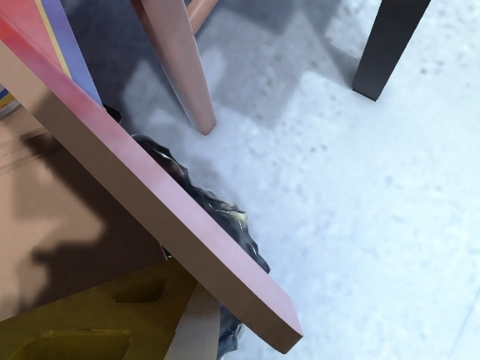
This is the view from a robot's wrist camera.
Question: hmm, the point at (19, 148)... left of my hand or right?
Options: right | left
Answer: left

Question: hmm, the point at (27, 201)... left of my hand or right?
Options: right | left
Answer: left

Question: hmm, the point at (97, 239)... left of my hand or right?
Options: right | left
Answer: left

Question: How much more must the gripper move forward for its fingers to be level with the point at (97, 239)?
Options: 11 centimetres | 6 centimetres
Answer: 6 centimetres

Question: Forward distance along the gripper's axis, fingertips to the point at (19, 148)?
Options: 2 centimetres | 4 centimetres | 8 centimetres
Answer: 8 centimetres

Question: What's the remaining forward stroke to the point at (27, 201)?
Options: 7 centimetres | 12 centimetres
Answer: 7 centimetres

